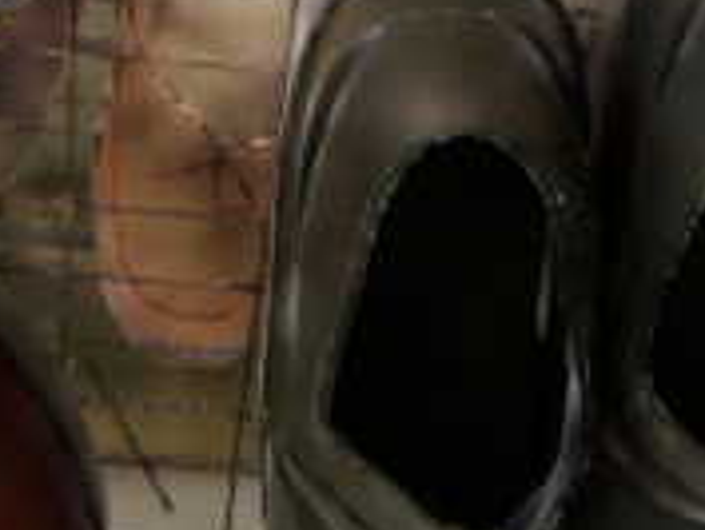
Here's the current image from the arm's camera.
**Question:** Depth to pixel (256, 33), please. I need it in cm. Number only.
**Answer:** 64.9

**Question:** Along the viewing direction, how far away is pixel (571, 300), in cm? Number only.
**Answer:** 40.5

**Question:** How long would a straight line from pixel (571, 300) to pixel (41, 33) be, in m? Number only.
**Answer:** 0.285

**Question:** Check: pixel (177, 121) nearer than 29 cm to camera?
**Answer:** no

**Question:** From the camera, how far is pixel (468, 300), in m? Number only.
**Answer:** 0.473

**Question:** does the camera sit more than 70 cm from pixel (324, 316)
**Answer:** no

